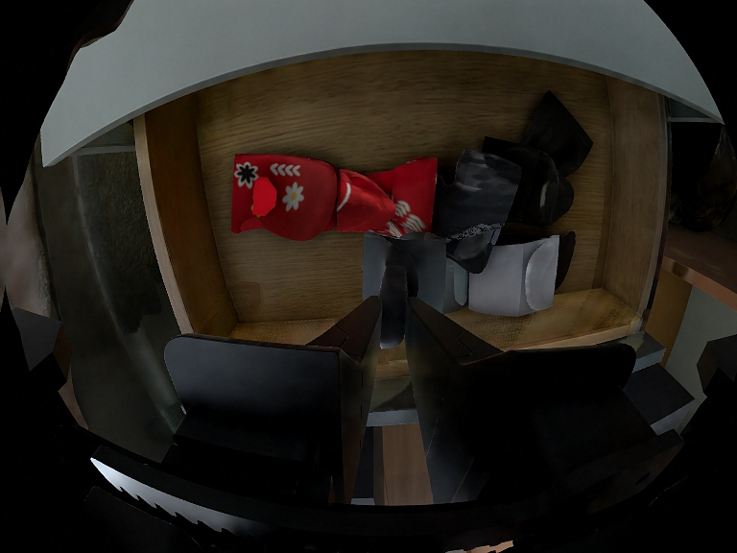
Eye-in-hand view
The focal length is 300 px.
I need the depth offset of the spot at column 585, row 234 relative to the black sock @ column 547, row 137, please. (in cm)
Approximately 3.9 centimetres
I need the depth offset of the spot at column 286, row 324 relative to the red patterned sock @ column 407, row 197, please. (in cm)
Approximately 5.5 centimetres
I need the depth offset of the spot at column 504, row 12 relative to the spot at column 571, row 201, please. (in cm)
Approximately -12.2 centimetres
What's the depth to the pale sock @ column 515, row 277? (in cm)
Approximately 20.6 centimetres
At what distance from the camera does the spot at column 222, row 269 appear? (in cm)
Approximately 23.5 centimetres
